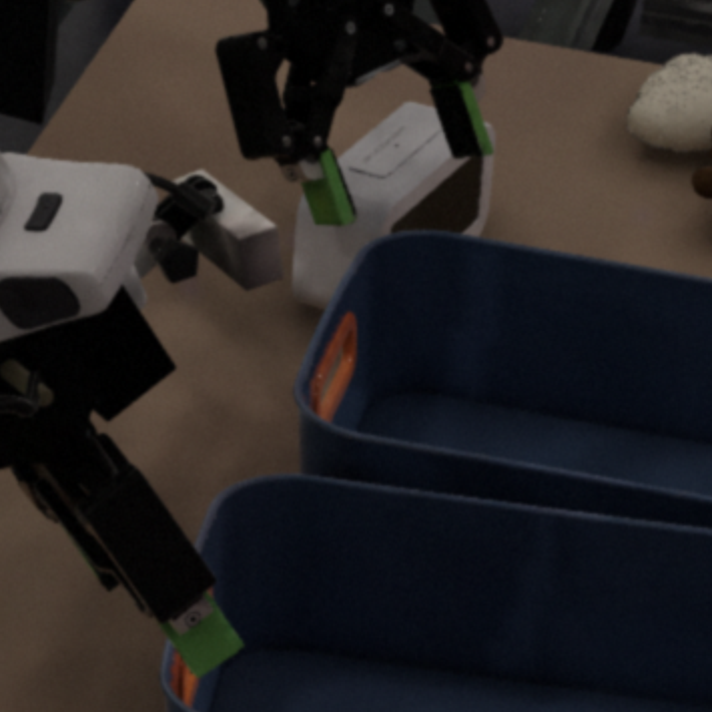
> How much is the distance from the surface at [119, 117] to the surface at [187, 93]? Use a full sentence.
The actual distance between the surface at [119, 117] and the surface at [187, 93] is close to 0.05 meters.
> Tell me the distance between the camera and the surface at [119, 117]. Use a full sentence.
From where the picture was taken, the surface at [119, 117] is about 2.49 meters away.
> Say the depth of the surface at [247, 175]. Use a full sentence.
The camera is separated from the surface at [247, 175] by 2.45 meters.
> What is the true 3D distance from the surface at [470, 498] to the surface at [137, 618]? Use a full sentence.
The surface at [137, 618] lies at a distance from the surface at [470, 498] of about 0.17 meters.
